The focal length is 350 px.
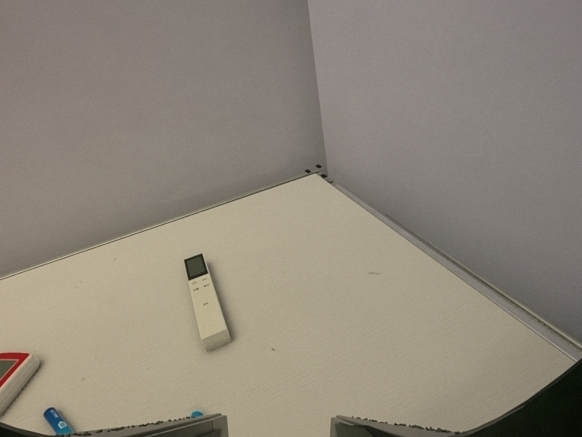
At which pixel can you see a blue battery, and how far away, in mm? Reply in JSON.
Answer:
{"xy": [51, 416], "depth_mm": 320}

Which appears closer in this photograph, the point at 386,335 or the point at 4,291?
the point at 386,335

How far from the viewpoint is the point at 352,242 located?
48.4 centimetres

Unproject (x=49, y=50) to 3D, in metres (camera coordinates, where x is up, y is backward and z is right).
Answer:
(0.233, -0.482, -0.335)

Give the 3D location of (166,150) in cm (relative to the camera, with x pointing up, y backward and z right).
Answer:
(11.7, -60.1, -21.6)

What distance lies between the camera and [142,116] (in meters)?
0.564

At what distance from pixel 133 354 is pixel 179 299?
84 millimetres

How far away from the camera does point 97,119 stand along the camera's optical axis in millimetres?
540

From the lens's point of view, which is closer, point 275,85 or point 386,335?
point 386,335

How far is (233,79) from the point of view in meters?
0.594

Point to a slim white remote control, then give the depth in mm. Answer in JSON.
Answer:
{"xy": [213, 321], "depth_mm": 372}

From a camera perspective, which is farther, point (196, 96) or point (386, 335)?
point (196, 96)

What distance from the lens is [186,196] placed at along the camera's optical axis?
0.651m

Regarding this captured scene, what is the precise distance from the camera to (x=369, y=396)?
0.299 meters

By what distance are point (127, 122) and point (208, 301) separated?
13.37 inches

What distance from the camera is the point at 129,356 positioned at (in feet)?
1.240

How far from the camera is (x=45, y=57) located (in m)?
0.484

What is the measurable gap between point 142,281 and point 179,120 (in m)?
0.273

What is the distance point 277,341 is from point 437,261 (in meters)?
0.229
